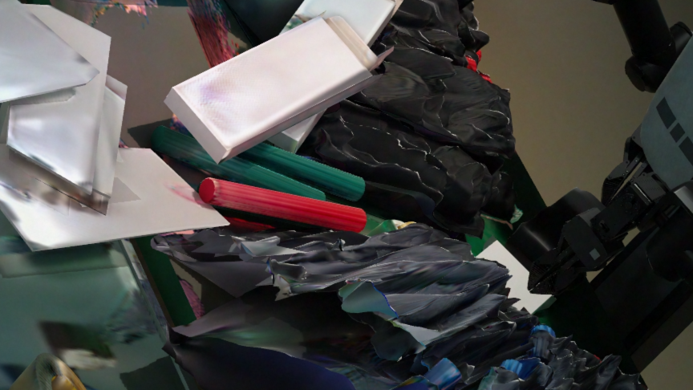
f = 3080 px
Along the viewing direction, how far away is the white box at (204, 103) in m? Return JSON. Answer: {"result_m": 4.48}
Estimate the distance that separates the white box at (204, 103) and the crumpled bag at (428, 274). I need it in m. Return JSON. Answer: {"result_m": 0.44}
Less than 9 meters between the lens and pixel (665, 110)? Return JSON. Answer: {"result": true}
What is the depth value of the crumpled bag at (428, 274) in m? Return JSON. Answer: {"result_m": 4.29}
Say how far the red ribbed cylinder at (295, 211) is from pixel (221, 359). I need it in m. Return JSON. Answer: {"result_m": 0.47}
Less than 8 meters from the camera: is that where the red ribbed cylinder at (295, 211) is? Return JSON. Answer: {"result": true}
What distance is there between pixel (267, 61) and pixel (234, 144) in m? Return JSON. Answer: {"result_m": 0.18}
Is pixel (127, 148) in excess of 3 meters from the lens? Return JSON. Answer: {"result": true}
